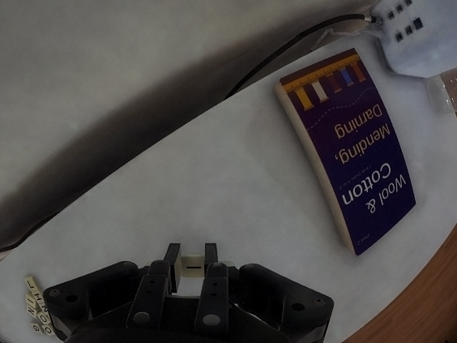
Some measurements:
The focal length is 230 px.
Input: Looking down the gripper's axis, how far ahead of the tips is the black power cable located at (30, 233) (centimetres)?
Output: 8.7 centimetres
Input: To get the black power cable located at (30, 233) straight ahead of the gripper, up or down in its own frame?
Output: down
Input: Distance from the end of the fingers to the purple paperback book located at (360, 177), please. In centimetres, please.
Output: 16.8 centimetres
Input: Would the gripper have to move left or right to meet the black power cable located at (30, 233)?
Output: left
